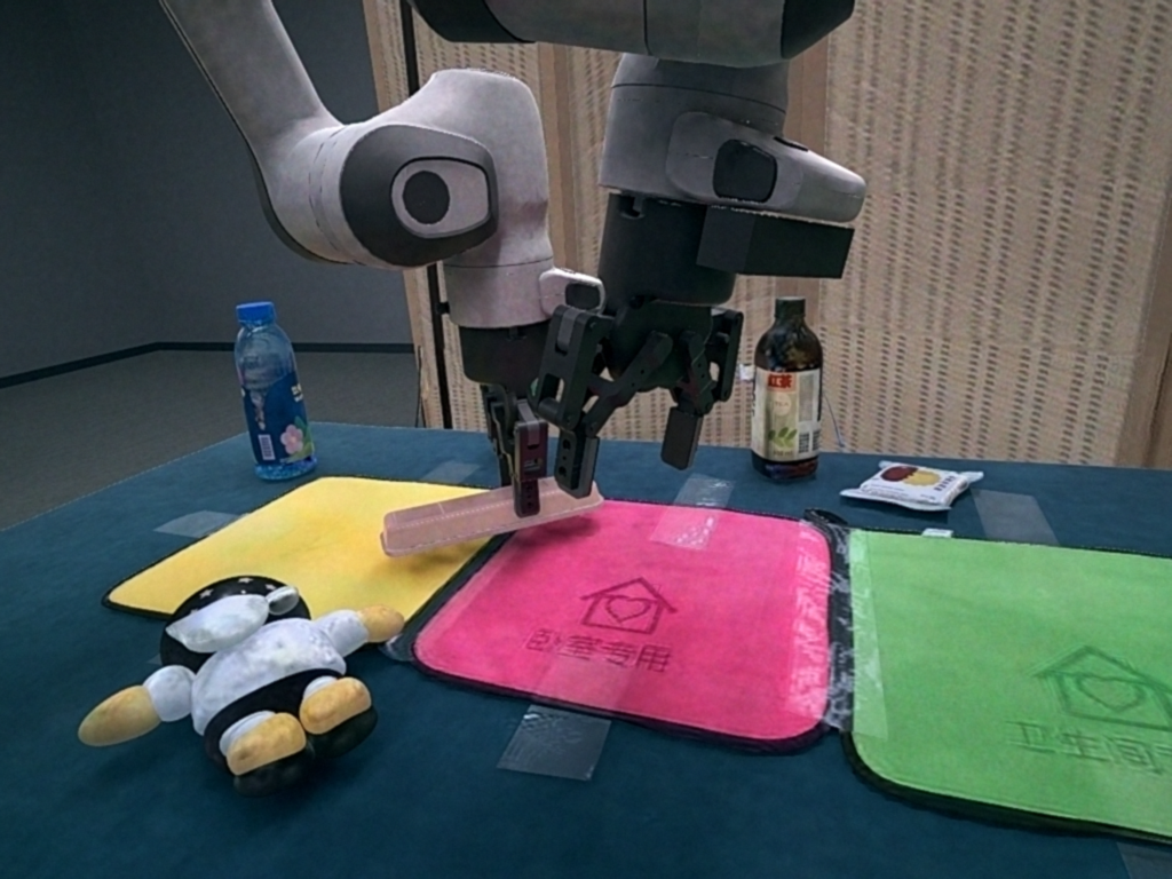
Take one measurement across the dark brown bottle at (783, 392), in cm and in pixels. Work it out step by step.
Real size: about 16.2 cm
Edge pixels: (769, 328), (803, 476)
Size in the image = sqrt((803 - 769)^2 + (476 - 328)^2) = 152 px
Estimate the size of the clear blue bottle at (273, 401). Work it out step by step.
Real size: about 18.7 cm
Edge pixels: (259, 322), (288, 477)
Size in the image = sqrt((288 - 259)^2 + (477 - 322)^2) = 158 px
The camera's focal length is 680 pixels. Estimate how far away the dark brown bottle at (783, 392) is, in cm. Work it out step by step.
Depth = focal length * real size / size in the image = 680 * 16.2 / 152 = 72.5 cm
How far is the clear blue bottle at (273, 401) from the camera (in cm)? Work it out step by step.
Depth = focal length * real size / size in the image = 680 * 18.7 / 158 = 80.5 cm
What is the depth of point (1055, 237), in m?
1.04
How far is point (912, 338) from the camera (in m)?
1.11
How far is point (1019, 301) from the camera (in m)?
1.07
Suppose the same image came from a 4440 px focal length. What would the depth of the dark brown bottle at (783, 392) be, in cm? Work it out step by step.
Depth = focal length * real size / size in the image = 4440 * 16.2 / 152 = 473.2 cm
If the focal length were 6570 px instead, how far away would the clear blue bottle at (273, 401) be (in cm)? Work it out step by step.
Depth = focal length * real size / size in the image = 6570 * 18.7 / 158 = 777.6 cm
